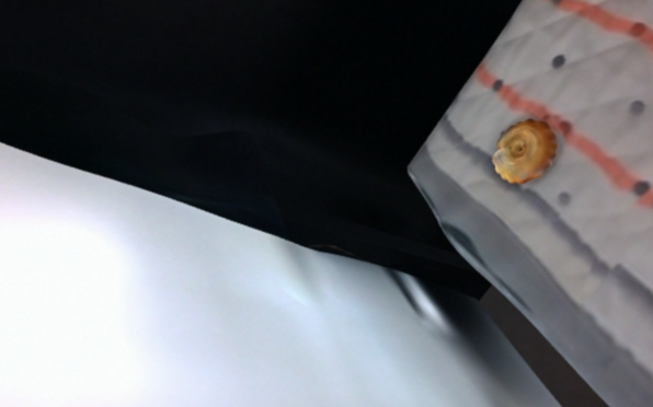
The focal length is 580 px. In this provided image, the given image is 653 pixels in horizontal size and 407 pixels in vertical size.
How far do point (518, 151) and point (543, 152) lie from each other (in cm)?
1.8

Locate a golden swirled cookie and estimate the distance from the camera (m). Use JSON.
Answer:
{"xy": [534, 152], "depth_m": 0.358}

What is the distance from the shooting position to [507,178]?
1.227ft

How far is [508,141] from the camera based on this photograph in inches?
14.74

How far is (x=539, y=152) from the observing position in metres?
0.357

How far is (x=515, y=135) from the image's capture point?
0.371 meters

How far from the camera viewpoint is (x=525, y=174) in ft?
1.194

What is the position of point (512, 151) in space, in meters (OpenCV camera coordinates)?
(0.120, -0.034, 0.373)

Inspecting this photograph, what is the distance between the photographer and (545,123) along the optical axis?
1.196 feet

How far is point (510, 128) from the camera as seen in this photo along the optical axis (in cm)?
38.0

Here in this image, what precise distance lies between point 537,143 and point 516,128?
1.9cm

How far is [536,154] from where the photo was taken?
358 millimetres

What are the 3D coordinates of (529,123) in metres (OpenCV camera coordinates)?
(0.131, -0.052, 0.371)
